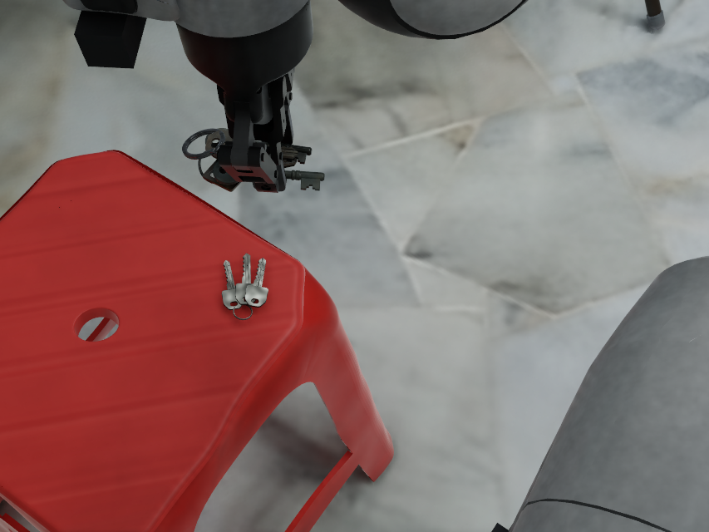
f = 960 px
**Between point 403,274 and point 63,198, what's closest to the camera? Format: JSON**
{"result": "point 63,198"}

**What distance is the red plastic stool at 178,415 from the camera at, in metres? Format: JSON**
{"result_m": 0.72}

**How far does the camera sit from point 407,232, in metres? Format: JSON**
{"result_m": 1.30}

